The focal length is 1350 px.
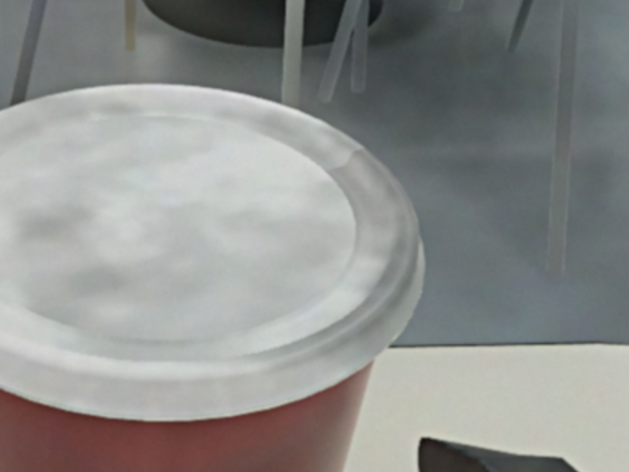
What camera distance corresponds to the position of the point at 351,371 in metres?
0.21

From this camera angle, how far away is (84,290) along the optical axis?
208 mm

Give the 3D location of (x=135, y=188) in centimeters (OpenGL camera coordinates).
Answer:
(-3.1, 0.8, -23.3)

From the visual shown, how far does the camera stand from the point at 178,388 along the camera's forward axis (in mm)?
192

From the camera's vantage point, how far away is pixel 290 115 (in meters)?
0.26

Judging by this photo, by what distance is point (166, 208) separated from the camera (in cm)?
22.9

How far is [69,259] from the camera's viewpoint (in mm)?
214

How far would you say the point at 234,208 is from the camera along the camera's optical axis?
231 mm

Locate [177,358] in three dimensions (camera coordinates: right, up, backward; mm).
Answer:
(-20, -18, -199)

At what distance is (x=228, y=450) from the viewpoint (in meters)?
0.21

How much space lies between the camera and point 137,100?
0.26 metres

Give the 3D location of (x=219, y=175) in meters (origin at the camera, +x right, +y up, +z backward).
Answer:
(-0.017, 0.011, -0.239)
